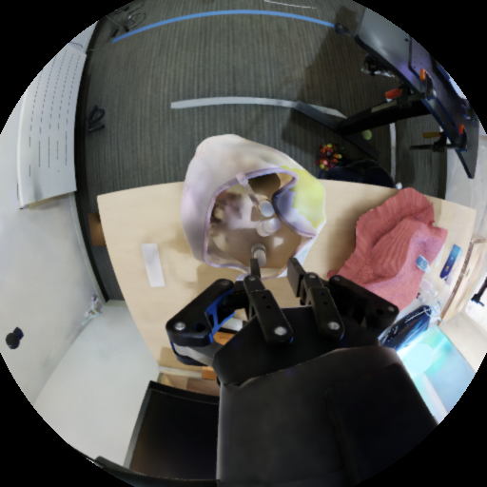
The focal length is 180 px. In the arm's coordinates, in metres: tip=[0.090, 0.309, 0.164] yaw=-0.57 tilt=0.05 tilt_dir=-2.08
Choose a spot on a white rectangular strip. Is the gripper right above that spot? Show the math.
White rectangular strip: pixel (152, 254)
Spot straight below the gripper: (262, 236)
Offset right in the picture ~ -0.200 m
Offset up in the picture ~ -0.052 m
Picture right, in the arm's axes = (cos(yaw), sin(yaw)) = (cos(-0.57), sin(-0.57)) = (0.842, -0.540)
Picture up, in the arm's axes = (-sin(yaw), cos(yaw)) = (0.540, 0.842)
Move = offset right * picture right + offset up * picture up = -0.200 * (0.842, -0.540) + (-0.052) * (0.540, 0.842) = (-0.196, 0.064) m
Goal = tip + move = (0.090, 0.309) + (-0.196, 0.064) = (-0.106, 0.373) m
Length of the move = sqrt((-0.196)**2 + 0.064**2) = 0.206 m
Lined up (within 0.02 m)? 0.206 >= 0.02, so no
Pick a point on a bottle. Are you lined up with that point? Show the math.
Bottle: pixel (258, 249)
Spot straight below the gripper: (262, 236)
Offset right in the picture ~ -0.006 m
Offset up in the picture ~ -0.016 m
Picture right, in the arm's axes = (cos(yaw), sin(yaw)) = (cos(-0.57), sin(-0.57)) = (0.842, -0.540)
Picture up, in the arm's axes = (-sin(yaw), cos(yaw)) = (0.540, 0.842)
Move = offset right * picture right + offset up * picture up = -0.006 * (0.842, -0.540) + (-0.016) * (0.540, 0.842) = (-0.014, -0.010) m
Goal = tip + move = (0.090, 0.309) + (-0.014, -0.010) = (0.076, 0.299) m
Length of the move = sqrt((-0.014)**2 + (-0.010)**2) = 0.017 m
Lined up (within 0.02 m)? 0.017 < 0.02, so yes
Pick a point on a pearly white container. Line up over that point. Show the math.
Pearly white container: pixel (219, 156)
Spot straight below the gripper: (262, 236)
Offset right in the picture ~ -0.053 m
Offset up in the picture ~ 0.105 m
Picture right, in the arm's axes = (cos(yaw), sin(yaw)) = (cos(-0.57), sin(-0.57)) = (0.842, -0.540)
Picture up, in the arm's axes = (-sin(yaw), cos(yaw)) = (0.540, 0.842)
Move = offset right * picture right + offset up * picture up = -0.053 * (0.842, -0.540) + 0.105 * (0.540, 0.842) = (0.012, 0.117) m
Goal = tip + move = (0.090, 0.309) + (0.012, 0.117) = (0.102, 0.426) m
Length of the move = sqrt(0.012**2 + 0.117**2) = 0.118 m
Lined up to begin with (within 0.02 m)? 0.118 >= 0.02, so no
